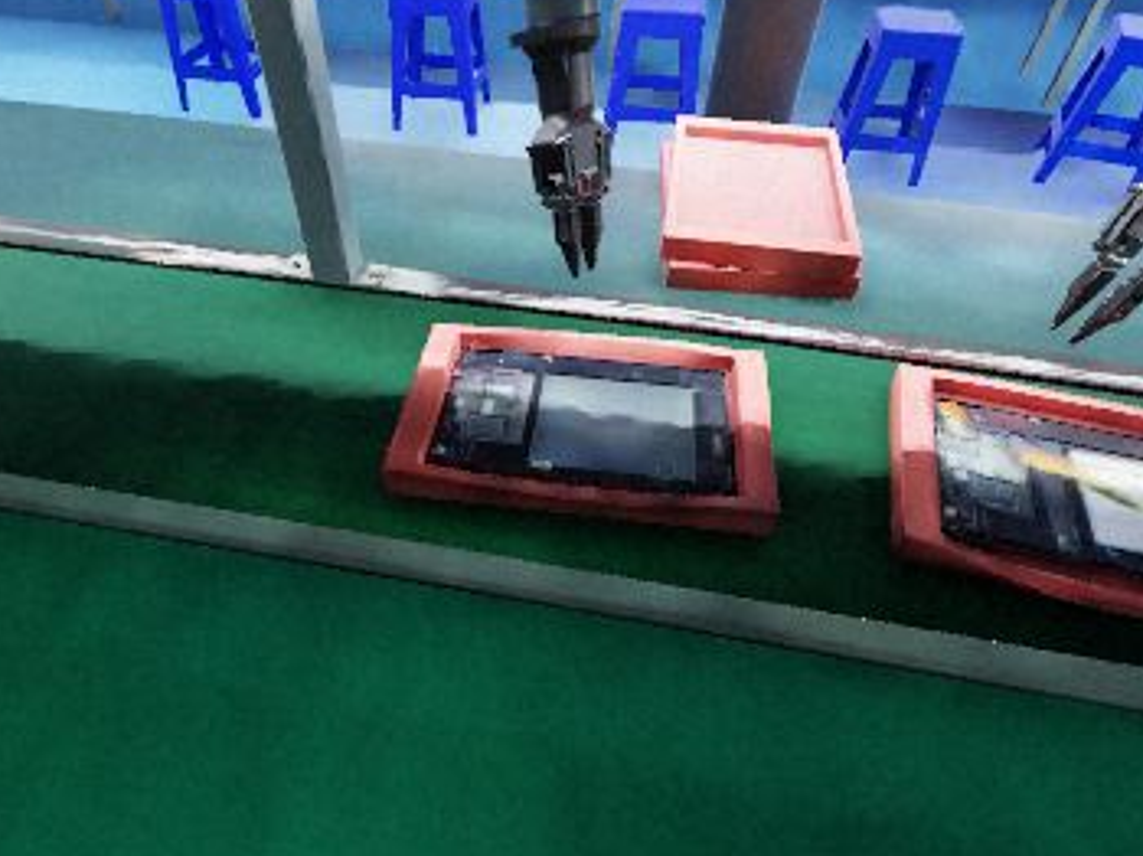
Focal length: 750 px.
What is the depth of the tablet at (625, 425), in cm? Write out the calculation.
Actual span ≈ 26.2 cm
Opposite edges: (444, 403), (730, 438)
Span in pixels = √((730 − 444)² + (438 − 403)²) = 288 px
Depth = focal length × actual span ÷ span in pixels = 750 × 26.2 ÷ 288 = 68.2 cm
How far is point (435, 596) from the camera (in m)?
0.57
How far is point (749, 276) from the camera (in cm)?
82.3
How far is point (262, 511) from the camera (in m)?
0.63
